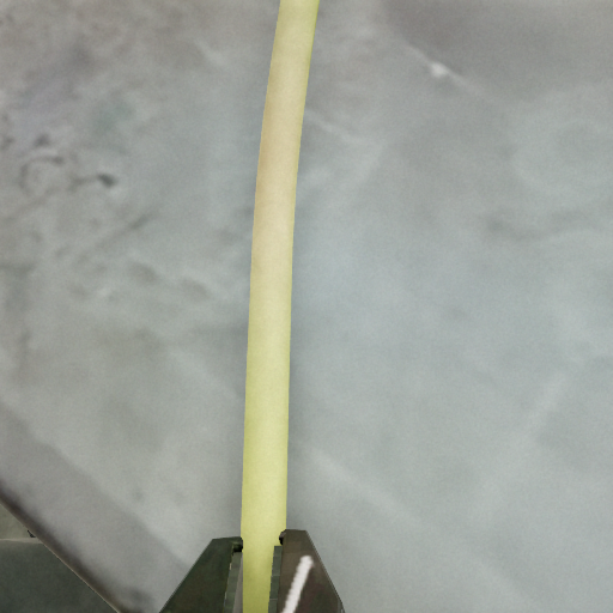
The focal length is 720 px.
Distance of the thin yellow-green stem at x=263, y=402 from the lens?
Answer: 106 millimetres
Estimate the camera's range to pixel x=54, y=563.
Answer: 369 millimetres
For this photo, is pixel x=298, y=610 or pixel x=281, y=114 closer to the camera?
Answer: pixel x=298, y=610
Depth comparison between pixel x=220, y=557 and pixel x=76, y=582: which is farther?
Answer: pixel x=76, y=582
